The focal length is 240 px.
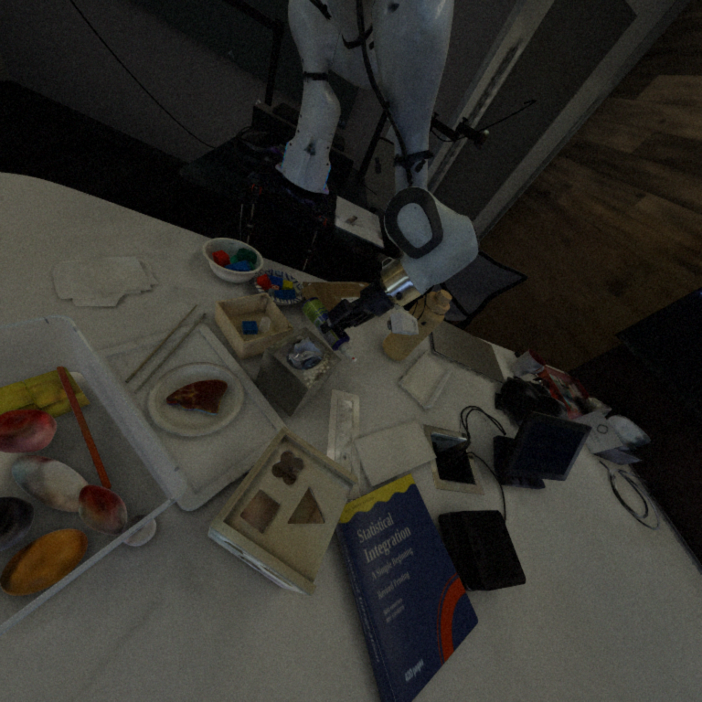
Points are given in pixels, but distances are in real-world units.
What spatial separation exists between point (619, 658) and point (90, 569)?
998 millimetres

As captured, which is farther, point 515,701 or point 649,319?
point 649,319

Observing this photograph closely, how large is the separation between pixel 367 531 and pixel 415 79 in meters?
0.709

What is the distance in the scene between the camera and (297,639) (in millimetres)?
341

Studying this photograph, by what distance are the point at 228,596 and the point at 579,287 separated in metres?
2.334

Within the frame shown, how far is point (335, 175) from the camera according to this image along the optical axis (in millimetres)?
1238

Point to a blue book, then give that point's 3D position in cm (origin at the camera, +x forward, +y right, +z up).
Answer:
(425, 607), at (38.8, 11.9, -40.8)

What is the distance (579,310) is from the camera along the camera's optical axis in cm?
164.4

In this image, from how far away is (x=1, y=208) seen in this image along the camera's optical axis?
1.750 feet

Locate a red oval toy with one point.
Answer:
(36, 434)

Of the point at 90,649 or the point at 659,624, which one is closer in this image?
the point at 90,649

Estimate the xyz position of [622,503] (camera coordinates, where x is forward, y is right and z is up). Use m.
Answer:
(0.846, 0.944, -0.528)

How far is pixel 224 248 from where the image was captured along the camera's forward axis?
712 mm

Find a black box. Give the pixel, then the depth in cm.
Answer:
(481, 552), 45.6 cm

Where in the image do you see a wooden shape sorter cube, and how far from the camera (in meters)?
[300, 529], 0.309 meters

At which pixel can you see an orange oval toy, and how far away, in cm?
(39, 567), 27.3 cm

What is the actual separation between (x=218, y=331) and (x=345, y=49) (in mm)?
738

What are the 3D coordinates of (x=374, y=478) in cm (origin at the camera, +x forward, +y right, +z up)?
(51.8, 5.0, -27.1)

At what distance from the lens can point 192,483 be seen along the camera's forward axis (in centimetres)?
38.9

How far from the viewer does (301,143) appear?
0.733m

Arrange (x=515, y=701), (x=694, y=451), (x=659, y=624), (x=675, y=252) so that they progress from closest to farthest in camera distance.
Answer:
(x=515, y=701) → (x=659, y=624) → (x=694, y=451) → (x=675, y=252)

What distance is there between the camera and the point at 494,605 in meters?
0.477
